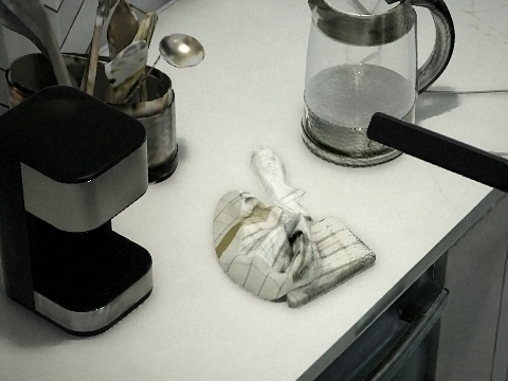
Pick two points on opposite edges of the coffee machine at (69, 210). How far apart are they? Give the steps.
True span: about 30.6 cm
Endpoints: (63, 85), (75, 336)
Apparent span = sqrt((75 - 63)^2 + (336 - 85)^2) = 251 px
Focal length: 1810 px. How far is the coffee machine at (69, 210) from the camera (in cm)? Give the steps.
Distance from the camera = focal length * true span / apparent span = 1810 * 30.6 / 251 = 220.7 cm
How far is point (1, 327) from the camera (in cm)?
223.1
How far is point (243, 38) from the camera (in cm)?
272.3
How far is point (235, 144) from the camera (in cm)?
252.2
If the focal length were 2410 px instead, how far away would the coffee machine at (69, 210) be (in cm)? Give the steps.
Distance from the camera = focal length * true span / apparent span = 2410 * 30.6 / 251 = 293.8 cm
